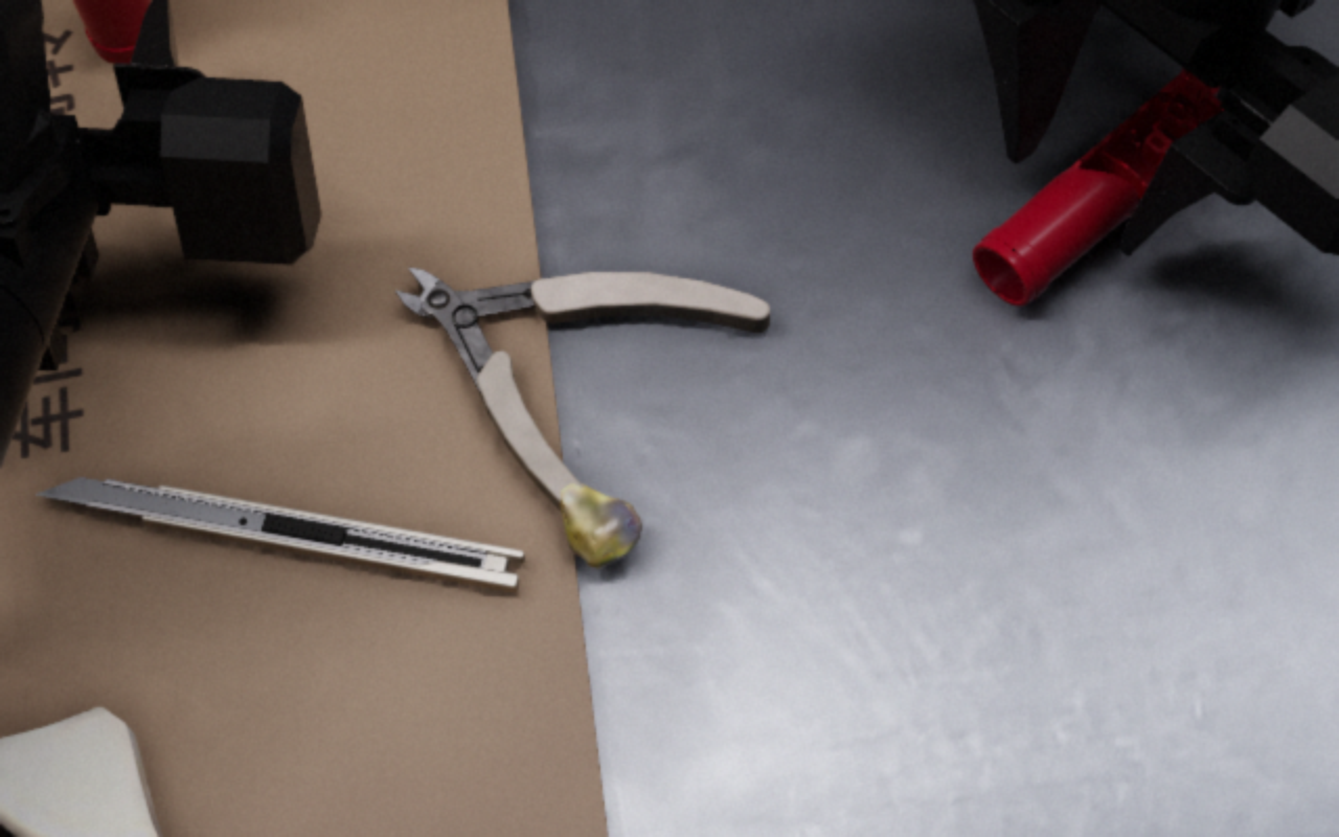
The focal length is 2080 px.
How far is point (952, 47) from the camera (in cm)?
75.6
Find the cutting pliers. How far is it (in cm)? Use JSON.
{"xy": [601, 522], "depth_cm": 65.7}
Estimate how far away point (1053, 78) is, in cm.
69.2
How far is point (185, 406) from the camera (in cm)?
69.7
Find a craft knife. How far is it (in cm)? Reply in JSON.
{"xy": [446, 559], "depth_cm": 66.4}
